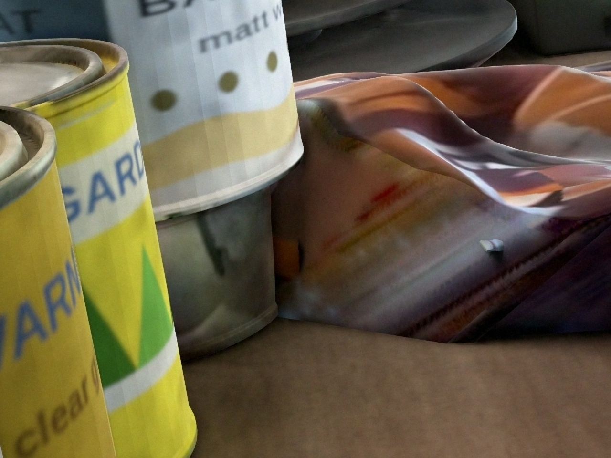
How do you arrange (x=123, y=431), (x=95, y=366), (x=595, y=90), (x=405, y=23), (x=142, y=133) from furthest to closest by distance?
(x=405, y=23) > (x=595, y=90) > (x=142, y=133) > (x=123, y=431) > (x=95, y=366)

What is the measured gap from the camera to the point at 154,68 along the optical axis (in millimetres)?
502

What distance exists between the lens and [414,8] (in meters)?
0.84

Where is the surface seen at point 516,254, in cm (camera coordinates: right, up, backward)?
(5.8, -0.7, -49.1)

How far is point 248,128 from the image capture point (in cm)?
52.3

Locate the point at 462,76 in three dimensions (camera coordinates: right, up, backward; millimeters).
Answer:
(56, 54, -642)

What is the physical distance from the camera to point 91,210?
0.43 m

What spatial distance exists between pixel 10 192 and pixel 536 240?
0.20 metres

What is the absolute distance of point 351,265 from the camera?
20.94 inches

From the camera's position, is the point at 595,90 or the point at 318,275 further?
the point at 595,90

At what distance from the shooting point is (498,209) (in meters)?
0.49

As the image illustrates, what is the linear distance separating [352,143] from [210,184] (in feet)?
0.14

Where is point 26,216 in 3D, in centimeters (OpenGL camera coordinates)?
(-5.1, 0.2, -33.0)

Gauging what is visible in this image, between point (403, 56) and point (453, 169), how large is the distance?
0.26 metres

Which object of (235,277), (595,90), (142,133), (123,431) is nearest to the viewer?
(123,431)

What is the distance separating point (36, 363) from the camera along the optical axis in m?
0.33

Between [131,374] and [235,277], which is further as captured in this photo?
[235,277]

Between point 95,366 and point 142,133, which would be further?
point 142,133

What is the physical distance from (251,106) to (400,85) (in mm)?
54

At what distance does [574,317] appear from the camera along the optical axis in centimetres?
50.7

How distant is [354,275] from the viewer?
532 mm

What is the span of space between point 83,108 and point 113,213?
0.03 metres
